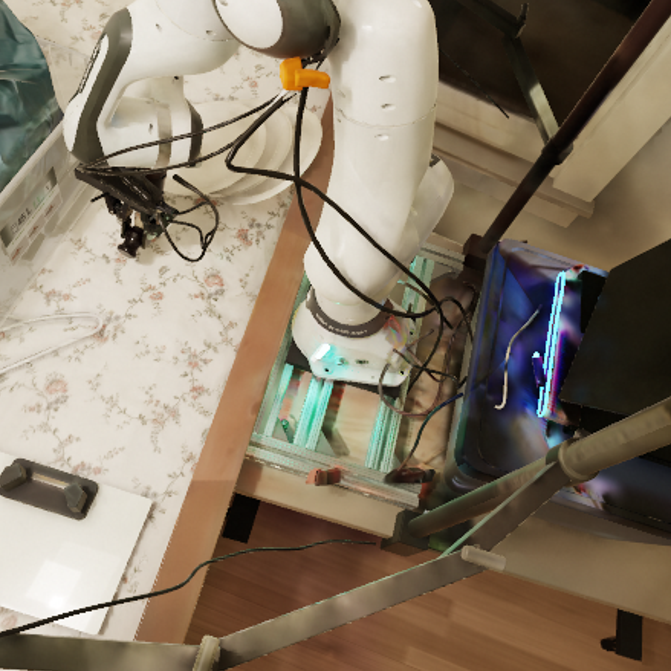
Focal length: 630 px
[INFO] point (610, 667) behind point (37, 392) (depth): 77.5 cm.
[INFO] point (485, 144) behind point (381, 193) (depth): 108.7 cm.
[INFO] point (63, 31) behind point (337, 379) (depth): 28.4 cm.
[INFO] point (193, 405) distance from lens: 110.4 cm.
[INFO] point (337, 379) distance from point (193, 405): 25.5 cm.
